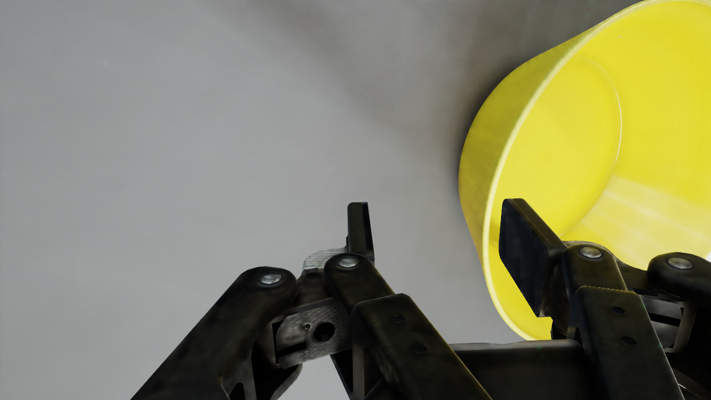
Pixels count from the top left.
How far apart are the jaw tips and point <622, 228>? Say it as you would aloud.
two hundred millimetres
Left or right: where is point <29, 380> relative to the jaws?
left
Give the lateral move that would center the gripper on point <389, 235>. Say it as you would aloud.
five millimetres left
